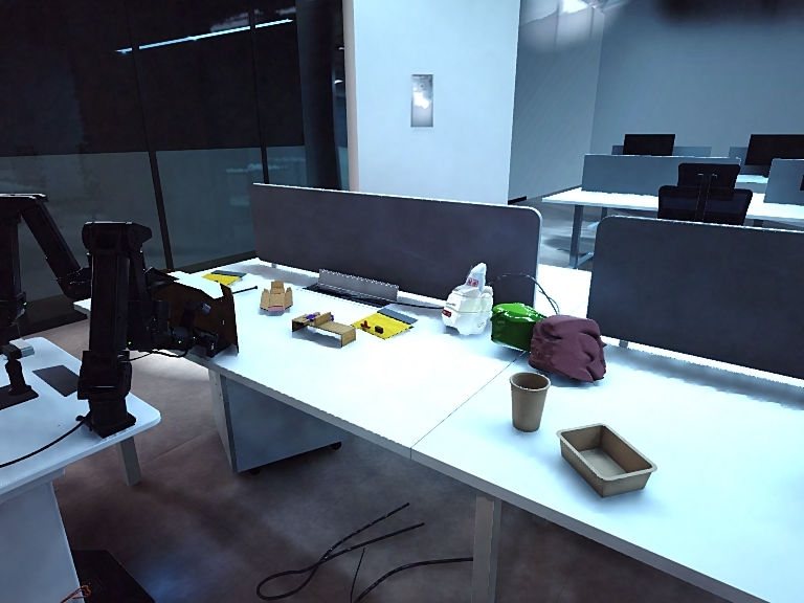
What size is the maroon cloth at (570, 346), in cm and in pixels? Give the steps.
Real size ≈ 16.5 cm
Endpoints: (531, 338), (603, 353)
Size in pixels = √((603 - 531)² + (353 - 338)²) = 74 px
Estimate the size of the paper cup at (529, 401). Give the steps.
Real size ≈ 11.5 cm
Endpoints: (529, 371), (529, 432)
Size in pixels = 432 - 371 = 61 px
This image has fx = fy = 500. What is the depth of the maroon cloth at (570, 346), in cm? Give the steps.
Depth = focal length × real size / size in pixels = 500 × 16.5 / 74 = 111.5 cm
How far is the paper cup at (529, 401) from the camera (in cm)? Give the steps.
Depth = focal length × real size / size in pixels = 500 × 11.5 / 61 = 94.3 cm
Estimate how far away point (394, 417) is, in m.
1.018
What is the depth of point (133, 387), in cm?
268.7
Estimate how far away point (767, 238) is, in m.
1.086
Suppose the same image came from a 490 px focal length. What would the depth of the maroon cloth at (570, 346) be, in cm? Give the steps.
Depth = focal length × real size / size in pixels = 490 × 16.5 / 74 = 109.3 cm
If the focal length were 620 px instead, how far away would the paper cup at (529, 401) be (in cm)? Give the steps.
Depth = focal length × real size / size in pixels = 620 × 11.5 / 61 = 116.9 cm
